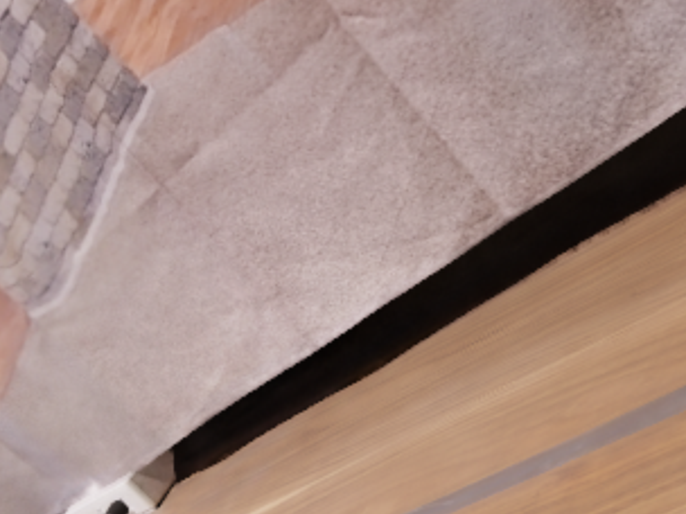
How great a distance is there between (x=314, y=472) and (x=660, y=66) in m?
0.419

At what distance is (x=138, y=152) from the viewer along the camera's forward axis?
0.704 meters

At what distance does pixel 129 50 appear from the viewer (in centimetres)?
66.5

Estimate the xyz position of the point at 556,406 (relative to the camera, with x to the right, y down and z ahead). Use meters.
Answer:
(0.132, 0.093, 0.483)

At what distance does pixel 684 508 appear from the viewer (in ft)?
1.112

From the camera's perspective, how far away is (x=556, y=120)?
0.569m

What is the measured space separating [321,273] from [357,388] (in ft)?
0.423

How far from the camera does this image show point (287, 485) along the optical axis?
2.294 ft

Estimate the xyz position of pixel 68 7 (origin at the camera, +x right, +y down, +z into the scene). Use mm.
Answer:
(-208, -193, 664)

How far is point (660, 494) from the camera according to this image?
14.05 inches

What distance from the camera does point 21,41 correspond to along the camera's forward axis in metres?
0.688

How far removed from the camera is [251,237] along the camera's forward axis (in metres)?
0.711

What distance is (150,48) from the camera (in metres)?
0.657

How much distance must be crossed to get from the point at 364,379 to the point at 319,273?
0.419 feet

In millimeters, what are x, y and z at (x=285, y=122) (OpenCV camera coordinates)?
(-43, -106, 649)
